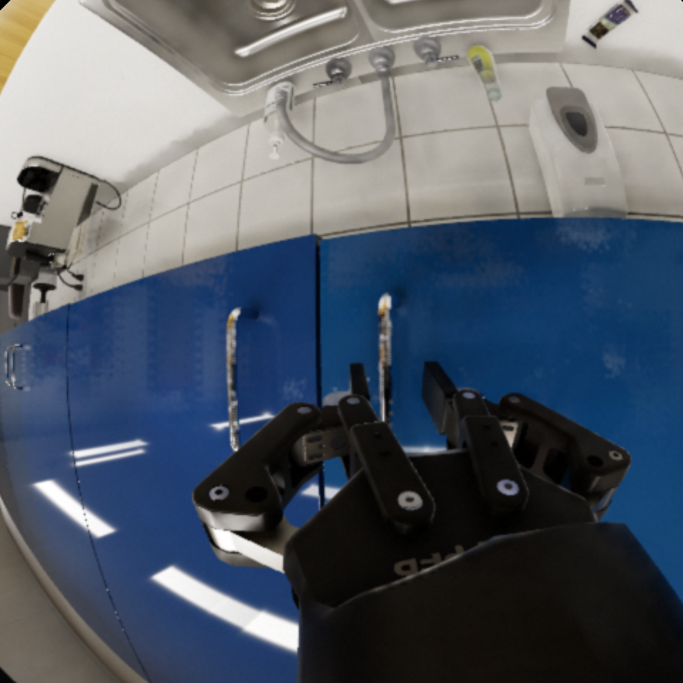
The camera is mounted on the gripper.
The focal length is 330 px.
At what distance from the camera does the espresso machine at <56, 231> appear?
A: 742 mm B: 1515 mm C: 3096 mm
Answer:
A
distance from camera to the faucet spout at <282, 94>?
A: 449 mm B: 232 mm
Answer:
A
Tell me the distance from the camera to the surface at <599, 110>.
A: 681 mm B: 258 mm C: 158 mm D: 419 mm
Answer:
D
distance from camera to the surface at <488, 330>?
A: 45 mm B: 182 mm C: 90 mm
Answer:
B
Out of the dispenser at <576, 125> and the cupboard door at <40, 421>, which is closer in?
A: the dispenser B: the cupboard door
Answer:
A
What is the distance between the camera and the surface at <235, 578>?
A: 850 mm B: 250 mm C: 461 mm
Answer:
B
